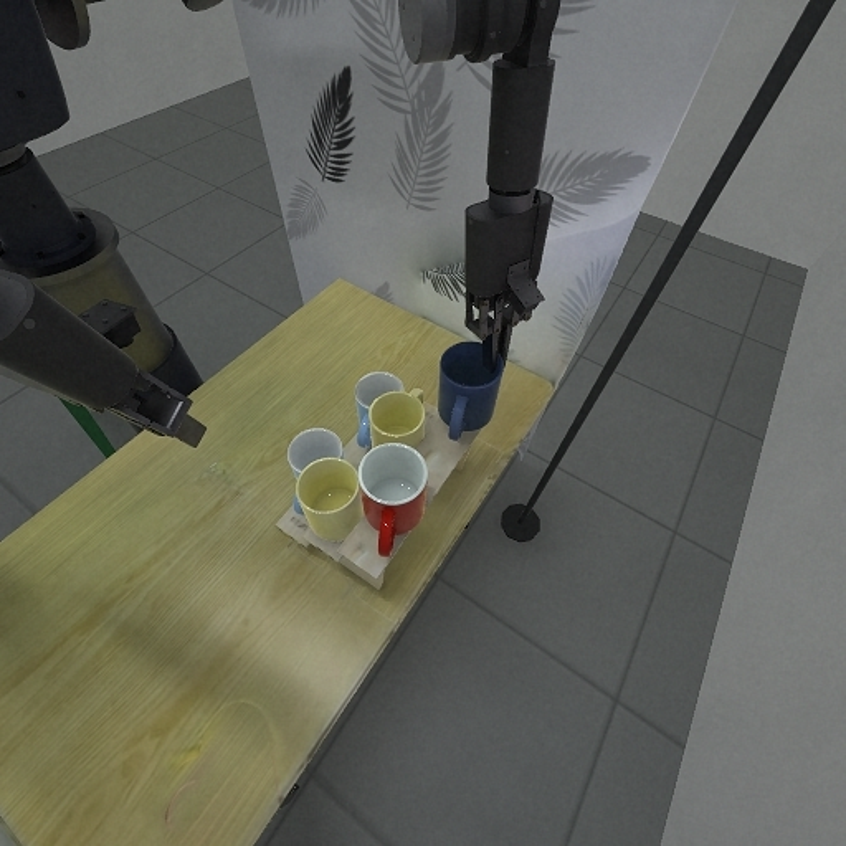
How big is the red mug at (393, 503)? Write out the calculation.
Real size ≈ 12.0 cm
Edges: (393, 442), (393, 540)
Size in the image = 540 − 442 = 98 px
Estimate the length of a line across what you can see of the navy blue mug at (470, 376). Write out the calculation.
Real size ≈ 11.8 cm
Edges: (467, 430), (473, 342)
Size in the image = √((473 − 467)² + (430 − 342)²) = 88 px
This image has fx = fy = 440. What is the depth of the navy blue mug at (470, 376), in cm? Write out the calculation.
Depth = focal length × real size ÷ size in the image = 440 × 11.8 ÷ 88 = 59.0 cm
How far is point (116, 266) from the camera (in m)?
0.706
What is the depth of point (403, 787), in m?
1.111
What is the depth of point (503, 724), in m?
1.194
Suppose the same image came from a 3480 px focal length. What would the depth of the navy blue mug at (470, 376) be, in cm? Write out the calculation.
Depth = focal length × real size ÷ size in the image = 3480 × 11.8 ÷ 88 = 466.6 cm
